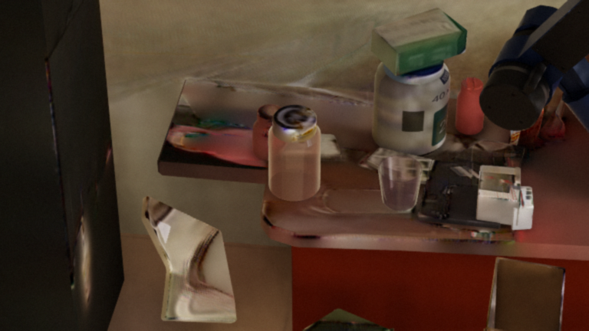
So how far away from us is the point at [529, 136] in this picture? In m, please. Tell me briefly.
Answer: It's about 2.87 m away.
So how far away from us is the green box at [423, 36] in this picture? In m, please. Tell me briefly.
Answer: It's about 2.77 m away.
So how far away from us is the bottle at [304, 157] in this picture? In m, please. Tell me briefly.
Answer: It's about 2.70 m away.
So how far away from us is the white tub at [423, 132] in this picture? In m, please. Tell me briefly.
Answer: It's about 2.83 m away.
So how far away from us is the open white box at [494, 203] in this picture? In m, please. Tell me briefly.
Answer: It's about 2.68 m away.
So how far away from us is the point at [472, 174] in this picture? In m, please. Tell me briefly.
Answer: It's about 2.80 m away.
Distance from camera: which is greater, the point at [521, 119] or the point at [87, 231]? Tell me briefly.
Answer: The farther one is the point at [87, 231].
At what distance from the camera does the point at [326, 318] appear? In m, please. Tell me briefly.
Answer: The depth is 2.79 m.
